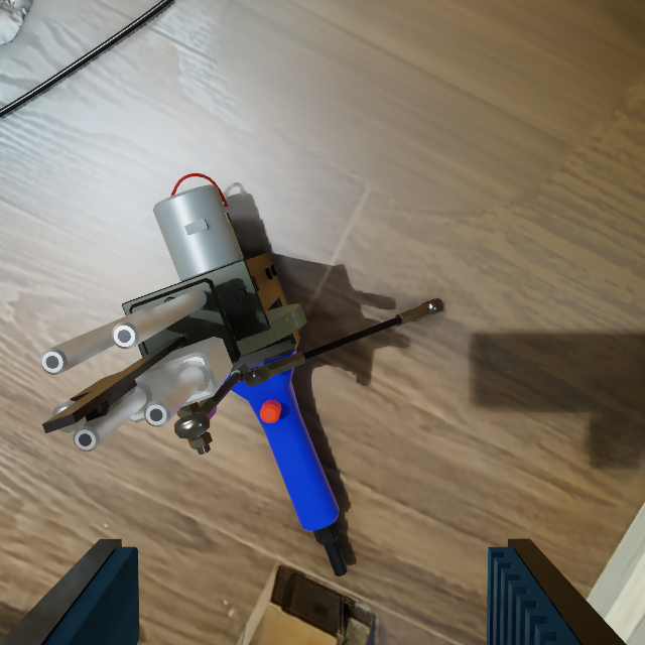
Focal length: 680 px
Question: Which way and how far, on each of its three axes, should the hand travel to reach the tufting gun near [246, 330], in m? Just the number. Positive means right and down and forward.
Answer: [-0.034, -0.026, +0.209]

Question: How far from the tips of my gripper is the black cable near [30, 95], in m? Just the number.
Answer: 0.416

Question: up or down in the cam view to aim at the surface at [290, 592]
Answer: down

Question: Please estimate the fingertips' distance from the surface at [150, 397]. Answer in m. Just the number.
Answer: 0.144

Question: How far ahead of your fingertips is the surface at [290, 592], counting only the way the gripper faces, in m? Just the number.
Answer: 0.331

Question: With respect to the gripper, is the surface at [290, 592] located on the left or on the right?
Answer: left

Question: Could you work out how far sideways the hand must move to line up with the surface at [198, 423], in m? Just the number. Use signs: + is right.
Answer: -0.045

